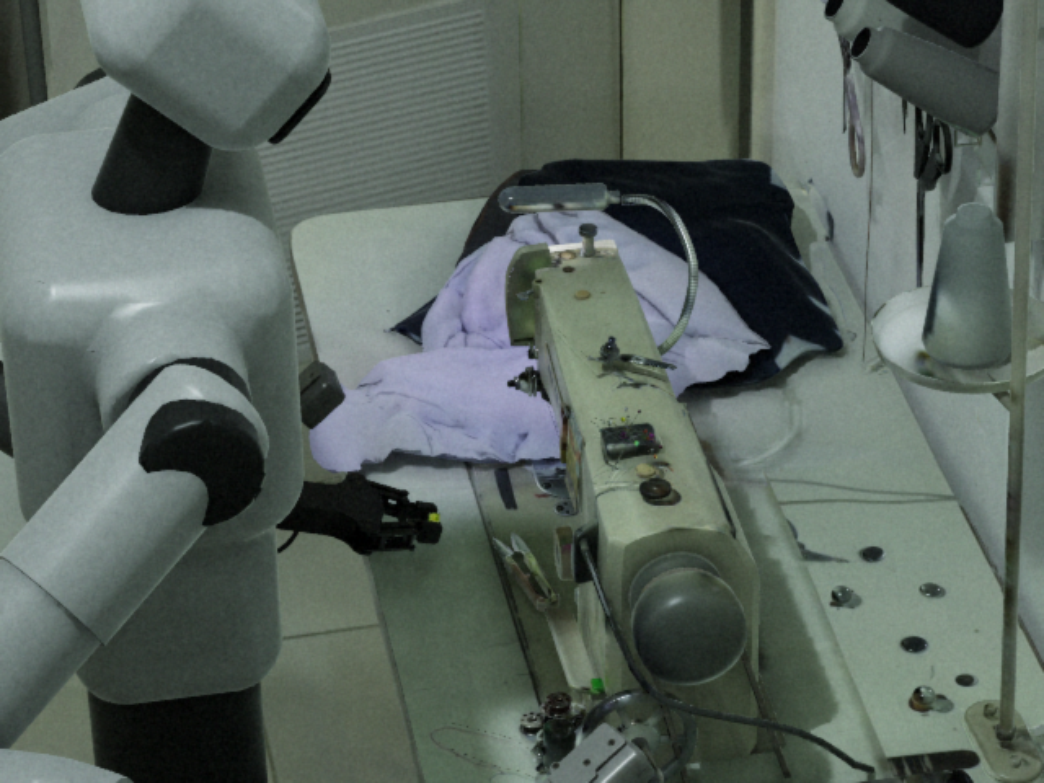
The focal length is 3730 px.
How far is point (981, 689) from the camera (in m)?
2.990
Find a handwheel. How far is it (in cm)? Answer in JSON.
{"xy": [702, 619], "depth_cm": 275.1}
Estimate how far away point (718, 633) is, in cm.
276.1
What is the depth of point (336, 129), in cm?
441.6
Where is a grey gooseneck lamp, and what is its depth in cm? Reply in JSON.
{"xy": [583, 193], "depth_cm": 311.9}
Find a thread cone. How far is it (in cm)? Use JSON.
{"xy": [968, 260], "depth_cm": 278.4}
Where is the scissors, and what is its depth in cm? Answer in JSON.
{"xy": [932, 167], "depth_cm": 307.9}
